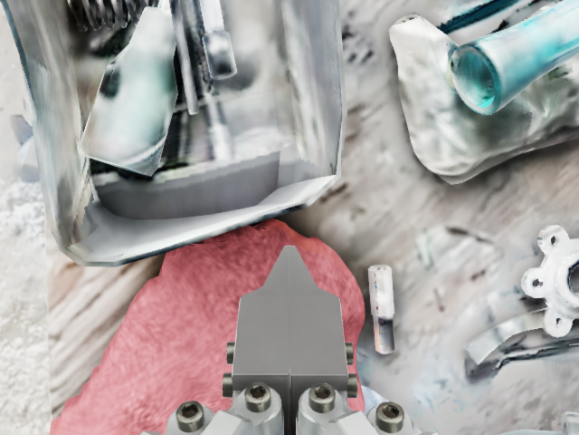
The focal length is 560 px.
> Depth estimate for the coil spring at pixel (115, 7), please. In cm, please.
26.9 cm
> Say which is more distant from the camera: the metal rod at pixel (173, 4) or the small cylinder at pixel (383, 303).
the small cylinder
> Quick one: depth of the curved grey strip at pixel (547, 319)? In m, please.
0.331 m
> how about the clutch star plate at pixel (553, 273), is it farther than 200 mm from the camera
yes
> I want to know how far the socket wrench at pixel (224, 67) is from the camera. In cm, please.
28.3 cm
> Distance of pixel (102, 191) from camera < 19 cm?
no
